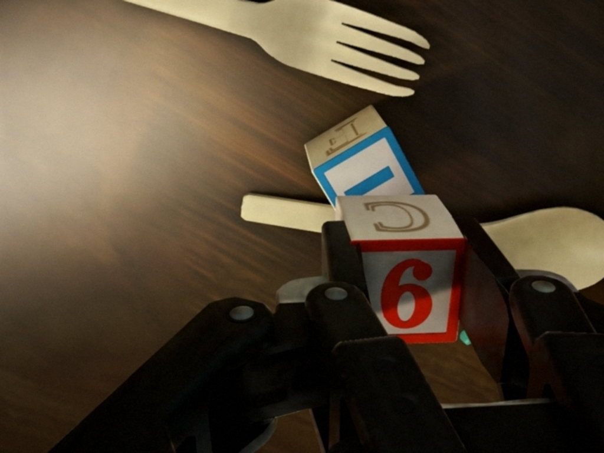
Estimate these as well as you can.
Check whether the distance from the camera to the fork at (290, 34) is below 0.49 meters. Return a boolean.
True
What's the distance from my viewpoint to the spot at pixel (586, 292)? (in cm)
27.4 centimeters.
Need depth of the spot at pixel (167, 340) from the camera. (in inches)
10.7 inches.
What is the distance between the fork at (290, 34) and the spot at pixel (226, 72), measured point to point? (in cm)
2.7 centimeters.
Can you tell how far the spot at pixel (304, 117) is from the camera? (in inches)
9.3 inches.
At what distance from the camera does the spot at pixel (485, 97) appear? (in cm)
23.8 centimeters.
